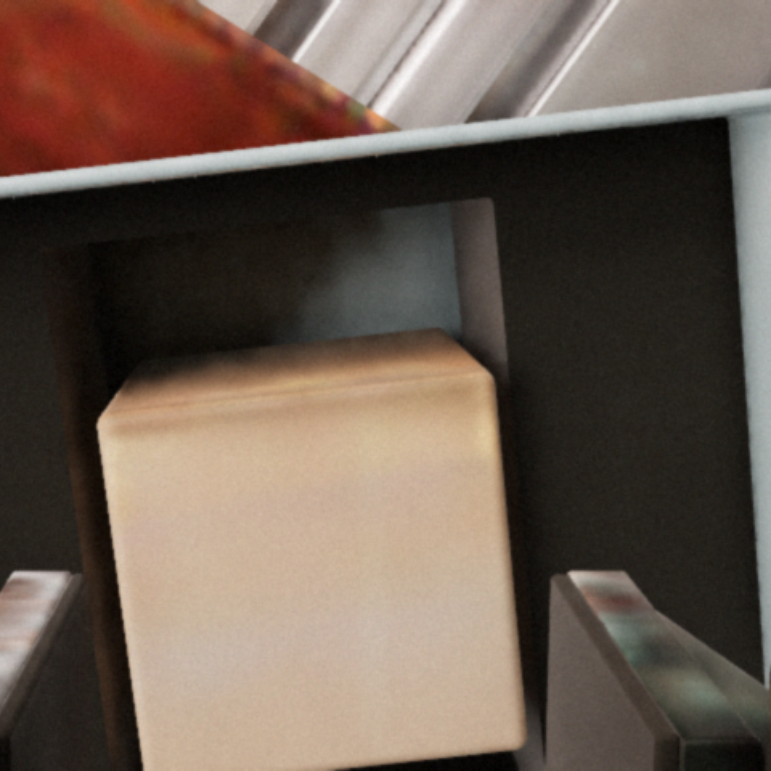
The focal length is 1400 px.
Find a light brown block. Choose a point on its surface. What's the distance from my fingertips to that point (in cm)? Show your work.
Where the fingertips would meet: pixel (318, 677), depth: about 12.3 cm
Light brown block: pixel (342, 537), depth: about 19.9 cm
Forward = object depth - fingertip depth = 19.9 - 12.3 = 7.6 cm
Right of the fingertips: about 0.5 cm
Down from the fingertips: about -0.4 cm
Total distance = sqrt(forward^2 + right^2 + down^2) = sqrt(7.6^2 + 0.5^2 + (-0.4)^2) = 7.6 cm
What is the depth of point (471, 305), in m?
0.237
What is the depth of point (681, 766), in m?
0.086
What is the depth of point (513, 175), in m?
0.199
